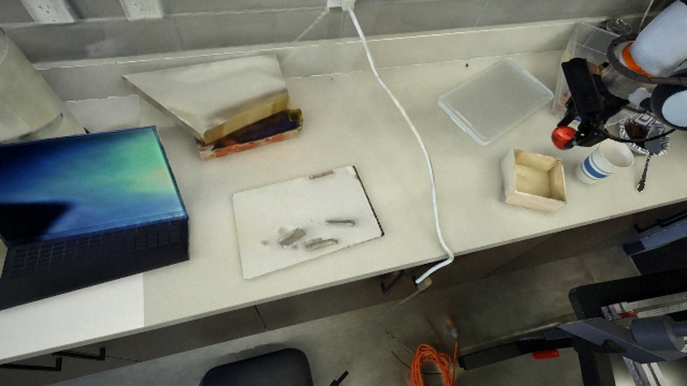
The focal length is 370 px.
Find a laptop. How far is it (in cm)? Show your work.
Position in the image: (89, 214)
Edge pixels: (79, 135), (97, 285)
Size in pixels = sqrt((97 - 79)^2 + (285 - 135)^2) = 151 px
Actual size: about 29.6 cm
Distance from the camera = focal length * actual size / size in pixels = 370 * 29.6 / 151 = 72.5 cm
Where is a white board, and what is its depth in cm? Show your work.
Position in the image: (265, 254)
Edge pixels: (238, 237), (368, 196)
Size in pixels = sqrt((368 - 238)^2 + (237 - 196)^2) = 136 px
Actual size: about 31.7 cm
Distance from the camera = focal length * actual size / size in pixels = 370 * 31.7 / 136 = 86.2 cm
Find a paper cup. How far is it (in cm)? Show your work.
Position in the image: (604, 165)
Edge pixels: (596, 148), (608, 175)
Size in pixels = sqrt((608 - 596)^2 + (175 - 148)^2) = 30 px
Actual size: about 7.6 cm
Distance from the camera = focal length * actual size / size in pixels = 370 * 7.6 / 30 = 93.7 cm
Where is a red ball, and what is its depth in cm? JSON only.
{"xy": [558, 142], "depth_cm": 86.9}
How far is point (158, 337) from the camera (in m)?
1.025
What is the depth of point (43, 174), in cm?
69.1
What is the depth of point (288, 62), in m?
1.009
